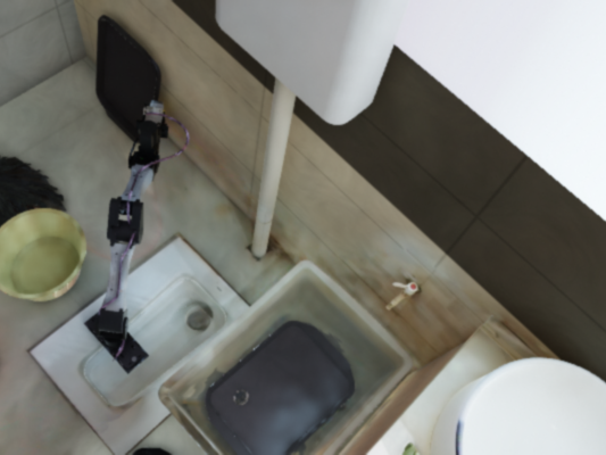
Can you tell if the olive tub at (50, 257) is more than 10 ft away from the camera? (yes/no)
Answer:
No.
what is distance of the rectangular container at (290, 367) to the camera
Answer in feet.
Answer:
6.1
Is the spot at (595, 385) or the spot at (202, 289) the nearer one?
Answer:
spot at (595, 385)
